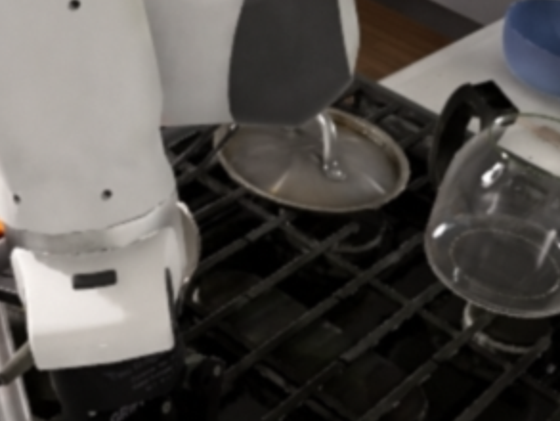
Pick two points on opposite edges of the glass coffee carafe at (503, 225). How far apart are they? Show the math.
Physical size ≈ 17.8 cm
Endpoints: (473, 303), (548, 116)
Apparent size = √((548 - 473)² + (303 - 116)²) = 201 px
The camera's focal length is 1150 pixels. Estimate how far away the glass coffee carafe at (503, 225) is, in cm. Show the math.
Depth = focal length · physical size / apparent size = 1150 · 17.8 / 201 = 101.8 cm
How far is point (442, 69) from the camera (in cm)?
141.7
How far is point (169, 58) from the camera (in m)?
0.569
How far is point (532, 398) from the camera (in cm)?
101.5
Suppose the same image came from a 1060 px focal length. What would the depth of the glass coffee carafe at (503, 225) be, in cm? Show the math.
Depth = focal length · physical size / apparent size = 1060 · 17.8 / 201 = 93.9 cm
